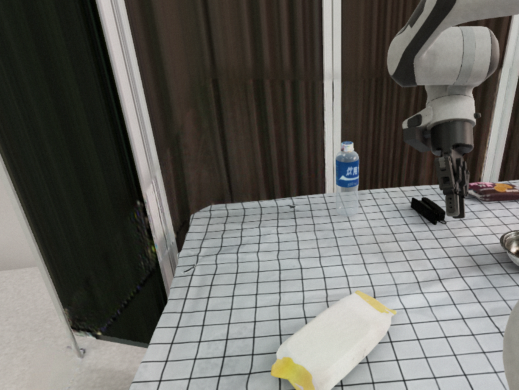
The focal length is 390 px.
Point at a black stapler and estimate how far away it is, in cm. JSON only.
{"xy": [426, 209], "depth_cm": 102.0}
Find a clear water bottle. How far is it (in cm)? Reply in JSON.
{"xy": [345, 202], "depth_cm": 103.6}
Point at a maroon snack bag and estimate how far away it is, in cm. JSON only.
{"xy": [496, 190], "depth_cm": 108.8}
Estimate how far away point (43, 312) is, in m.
1.751
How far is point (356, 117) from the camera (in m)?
1.174
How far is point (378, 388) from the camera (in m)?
0.589
